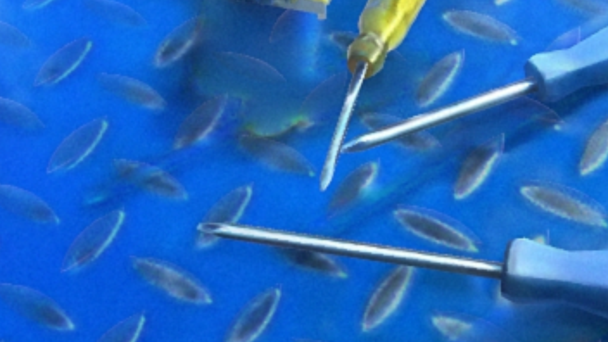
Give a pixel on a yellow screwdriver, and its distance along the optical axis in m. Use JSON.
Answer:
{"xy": [365, 52], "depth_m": 0.509}

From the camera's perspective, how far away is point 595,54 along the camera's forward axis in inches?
19.73

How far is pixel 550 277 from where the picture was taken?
0.432m

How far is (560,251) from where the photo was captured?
43.9 centimetres

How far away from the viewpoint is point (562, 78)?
0.496 meters

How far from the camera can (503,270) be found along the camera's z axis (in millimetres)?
434

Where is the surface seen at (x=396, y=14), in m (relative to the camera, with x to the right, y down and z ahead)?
(0.032, -0.054, 0.520)

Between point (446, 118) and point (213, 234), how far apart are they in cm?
9.1

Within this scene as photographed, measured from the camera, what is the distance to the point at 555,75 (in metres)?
0.495

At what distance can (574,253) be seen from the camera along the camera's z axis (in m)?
0.438

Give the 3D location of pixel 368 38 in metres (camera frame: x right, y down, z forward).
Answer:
(0.022, -0.045, 0.511)

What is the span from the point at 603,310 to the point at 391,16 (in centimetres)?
14.1

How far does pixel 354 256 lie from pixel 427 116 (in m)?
0.066

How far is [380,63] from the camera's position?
51.2 centimetres
